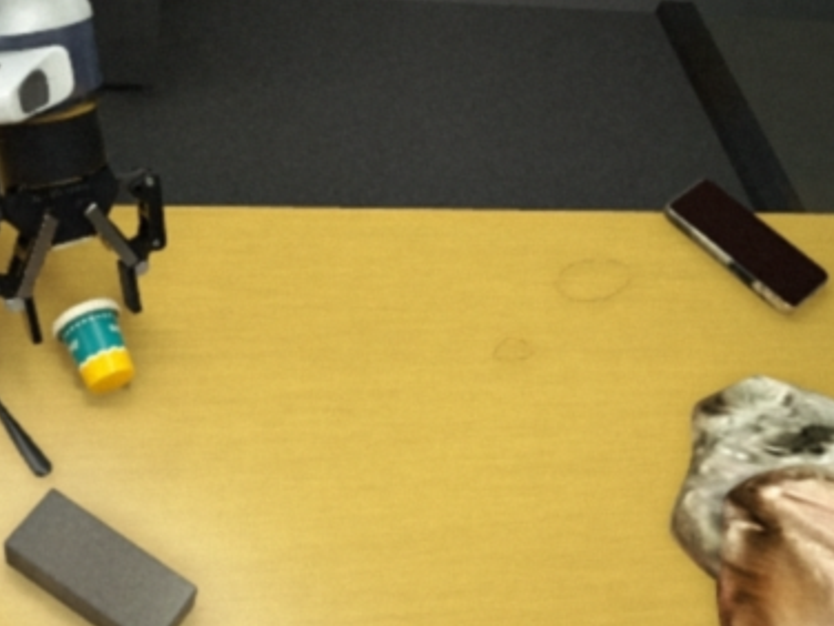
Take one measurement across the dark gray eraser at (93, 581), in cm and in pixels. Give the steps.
Physical size: about 5.5 cm
Endpoints: (73, 610), (125, 537)
Size in pixels = sqrt((125 - 73)^2 + (610 - 537)^2) = 90 px
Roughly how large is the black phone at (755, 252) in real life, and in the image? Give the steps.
Physical size: about 15.0 cm
Endpoints: (683, 192), (809, 297)
Size in pixels = sqrt((809 - 683)^2 + (297 - 192)^2) = 164 px
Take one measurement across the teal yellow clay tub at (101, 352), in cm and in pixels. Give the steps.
Physical size: about 5.9 cm
Endpoints: (83, 315), (118, 386)
Size in pixels = sqrt((118 - 83)^2 + (386 - 315)^2) = 79 px
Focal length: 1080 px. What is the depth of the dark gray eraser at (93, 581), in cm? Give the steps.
Depth = focal length * physical size / size in pixels = 1080 * 5.5 / 90 = 66.0 cm
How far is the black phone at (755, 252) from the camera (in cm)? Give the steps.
Depth = focal length * physical size / size in pixels = 1080 * 15.0 / 164 = 98.8 cm
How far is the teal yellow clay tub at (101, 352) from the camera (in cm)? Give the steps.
Depth = focal length * physical size / size in pixels = 1080 * 5.9 / 79 = 80.7 cm
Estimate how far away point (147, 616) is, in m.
0.685
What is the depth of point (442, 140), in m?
2.531
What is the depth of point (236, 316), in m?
0.882
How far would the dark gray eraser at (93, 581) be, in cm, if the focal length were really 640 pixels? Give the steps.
Depth = focal length * physical size / size in pixels = 640 * 5.5 / 90 = 39.1 cm
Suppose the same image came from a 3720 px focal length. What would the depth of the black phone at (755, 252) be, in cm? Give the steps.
Depth = focal length * physical size / size in pixels = 3720 * 15.0 / 164 = 340.2 cm
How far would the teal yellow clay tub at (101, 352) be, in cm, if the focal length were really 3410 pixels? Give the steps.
Depth = focal length * physical size / size in pixels = 3410 * 5.9 / 79 = 254.7 cm
